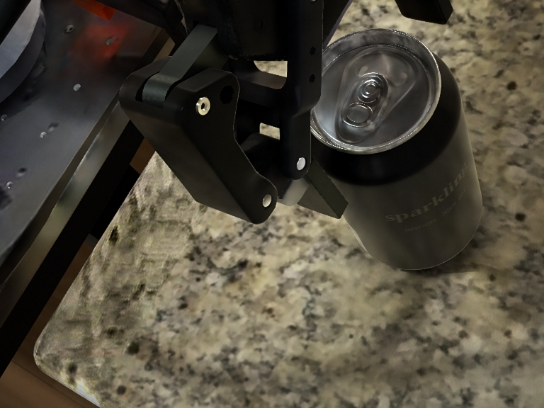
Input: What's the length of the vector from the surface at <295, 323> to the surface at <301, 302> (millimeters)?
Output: My estimate is 11 mm.
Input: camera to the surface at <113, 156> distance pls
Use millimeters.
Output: I'd say 607 mm.
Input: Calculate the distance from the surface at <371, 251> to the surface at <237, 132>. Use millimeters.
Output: Looks like 135 mm.
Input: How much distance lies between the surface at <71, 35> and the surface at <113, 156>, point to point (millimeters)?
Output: I get 94 mm.
